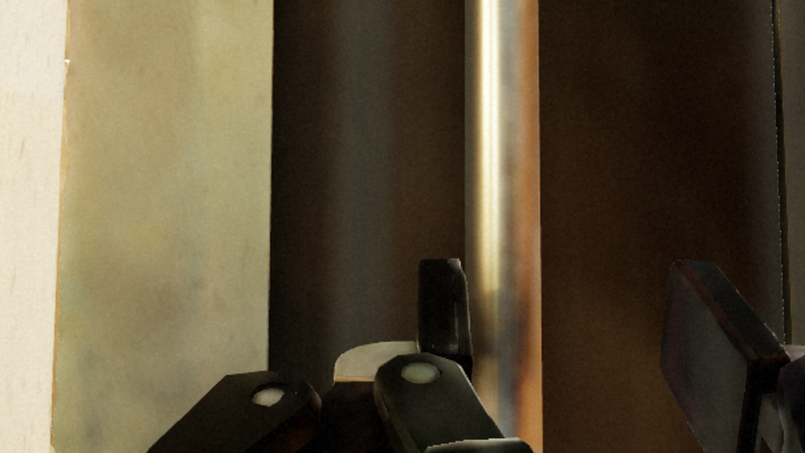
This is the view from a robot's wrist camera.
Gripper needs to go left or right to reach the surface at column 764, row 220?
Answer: right
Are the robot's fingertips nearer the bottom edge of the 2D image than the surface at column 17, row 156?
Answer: yes
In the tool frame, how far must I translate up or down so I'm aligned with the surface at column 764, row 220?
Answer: down by 19 millimeters
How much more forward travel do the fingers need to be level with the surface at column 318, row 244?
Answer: around 23 millimeters
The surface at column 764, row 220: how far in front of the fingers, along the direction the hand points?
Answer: around 90 millimeters
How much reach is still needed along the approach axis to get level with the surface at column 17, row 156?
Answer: around 21 millimeters
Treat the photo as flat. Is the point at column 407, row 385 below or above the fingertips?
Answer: below
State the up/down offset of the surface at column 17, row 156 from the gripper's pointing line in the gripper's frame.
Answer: up by 20 millimeters
